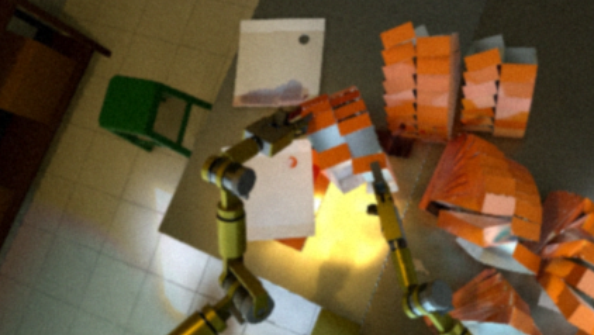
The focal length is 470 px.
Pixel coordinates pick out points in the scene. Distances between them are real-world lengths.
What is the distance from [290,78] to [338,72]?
0.175 m

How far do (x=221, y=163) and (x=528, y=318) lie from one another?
0.871m

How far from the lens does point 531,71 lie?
118.4cm

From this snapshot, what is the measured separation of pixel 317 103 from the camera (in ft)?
4.554

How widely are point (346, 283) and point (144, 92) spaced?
4.272ft

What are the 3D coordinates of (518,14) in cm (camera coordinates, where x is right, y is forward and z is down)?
(74.3, 149.2, -51.3)

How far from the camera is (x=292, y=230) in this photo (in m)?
1.570

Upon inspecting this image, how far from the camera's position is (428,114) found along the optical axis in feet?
4.372

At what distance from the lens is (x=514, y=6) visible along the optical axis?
4.924 ft

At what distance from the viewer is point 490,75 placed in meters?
1.236

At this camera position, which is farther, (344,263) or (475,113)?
(344,263)

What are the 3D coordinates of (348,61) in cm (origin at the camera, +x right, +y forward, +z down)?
(18.4, 164.1, -37.7)

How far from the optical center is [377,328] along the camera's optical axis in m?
1.455

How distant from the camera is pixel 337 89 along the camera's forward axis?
5.363 ft

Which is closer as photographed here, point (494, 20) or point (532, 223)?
point (532, 223)

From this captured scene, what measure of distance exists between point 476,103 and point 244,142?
0.683 meters

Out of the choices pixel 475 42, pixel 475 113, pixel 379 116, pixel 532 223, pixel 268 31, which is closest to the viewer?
pixel 532 223
